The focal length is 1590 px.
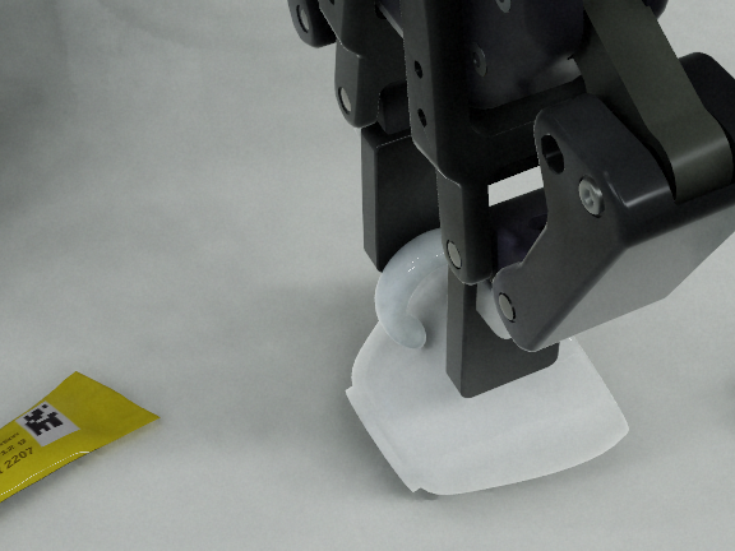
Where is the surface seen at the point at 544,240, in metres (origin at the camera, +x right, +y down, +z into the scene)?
(0.026, -0.005, 0.234)

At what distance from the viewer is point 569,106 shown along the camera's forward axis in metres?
0.219

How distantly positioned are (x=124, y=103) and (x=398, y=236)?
16.6 cm

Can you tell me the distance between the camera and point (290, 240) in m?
0.429

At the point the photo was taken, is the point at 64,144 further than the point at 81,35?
No

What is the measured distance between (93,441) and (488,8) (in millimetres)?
190

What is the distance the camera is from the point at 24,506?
37.4 centimetres

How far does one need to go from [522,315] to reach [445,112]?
1.36 inches

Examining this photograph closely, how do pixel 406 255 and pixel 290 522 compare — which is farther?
pixel 290 522

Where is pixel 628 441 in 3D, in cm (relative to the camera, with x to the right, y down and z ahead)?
(6.3, 4.0, 38.4)

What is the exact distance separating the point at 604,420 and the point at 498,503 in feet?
0.138

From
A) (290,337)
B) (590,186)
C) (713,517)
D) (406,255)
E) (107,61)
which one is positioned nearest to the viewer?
(590,186)

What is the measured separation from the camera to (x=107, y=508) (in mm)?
373

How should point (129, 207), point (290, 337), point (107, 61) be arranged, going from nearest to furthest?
point (290, 337) < point (129, 207) < point (107, 61)

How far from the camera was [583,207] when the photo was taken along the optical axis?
0.218 metres

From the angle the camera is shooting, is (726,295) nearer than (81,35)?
Yes

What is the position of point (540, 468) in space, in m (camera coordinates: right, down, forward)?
(0.038, 0.043, 0.352)

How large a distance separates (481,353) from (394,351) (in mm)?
51

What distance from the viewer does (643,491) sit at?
37.4 centimetres

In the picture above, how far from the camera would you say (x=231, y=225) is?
1.421 feet

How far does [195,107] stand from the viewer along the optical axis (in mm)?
464

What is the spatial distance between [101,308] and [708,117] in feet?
0.761

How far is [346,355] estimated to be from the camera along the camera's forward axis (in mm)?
403
